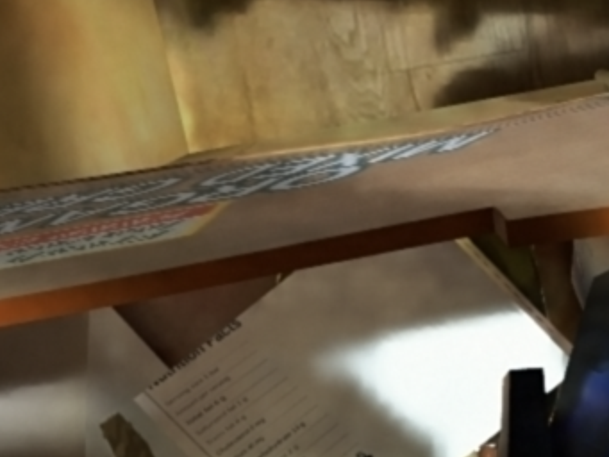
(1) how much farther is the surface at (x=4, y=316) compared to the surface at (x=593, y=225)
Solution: 4.3 cm.
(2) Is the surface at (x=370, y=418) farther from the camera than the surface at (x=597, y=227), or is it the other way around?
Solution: The surface at (x=370, y=418).
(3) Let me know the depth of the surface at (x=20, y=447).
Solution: 44.2 cm.
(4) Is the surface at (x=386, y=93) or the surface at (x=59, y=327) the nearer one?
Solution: The surface at (x=59, y=327).
